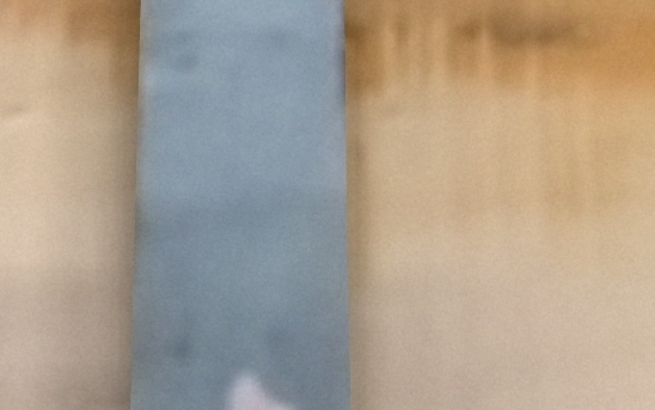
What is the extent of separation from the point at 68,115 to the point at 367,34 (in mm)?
73

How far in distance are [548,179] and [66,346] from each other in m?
0.116

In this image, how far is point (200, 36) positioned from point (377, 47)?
0.148 ft

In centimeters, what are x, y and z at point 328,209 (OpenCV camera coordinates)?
(-0.1, 0.1, 7.6)

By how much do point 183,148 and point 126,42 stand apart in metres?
0.042

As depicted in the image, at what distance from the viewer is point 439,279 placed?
10.3 centimetres

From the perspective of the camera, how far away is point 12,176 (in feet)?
0.299

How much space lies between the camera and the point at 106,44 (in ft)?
0.324

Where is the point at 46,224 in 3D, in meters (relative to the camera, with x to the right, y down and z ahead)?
(-0.065, 0.004, 0.091)

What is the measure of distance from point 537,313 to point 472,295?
1.5 centimetres

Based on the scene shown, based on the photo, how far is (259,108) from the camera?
7.8cm

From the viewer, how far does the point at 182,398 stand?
7.0 cm

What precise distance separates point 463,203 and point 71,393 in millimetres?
99

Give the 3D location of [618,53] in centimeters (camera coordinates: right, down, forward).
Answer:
(6.7, -3.5, 11.7)

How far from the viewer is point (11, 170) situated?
0.091 metres

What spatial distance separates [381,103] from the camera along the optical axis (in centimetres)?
10.7

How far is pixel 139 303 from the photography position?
2.83 inches

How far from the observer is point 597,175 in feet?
0.368
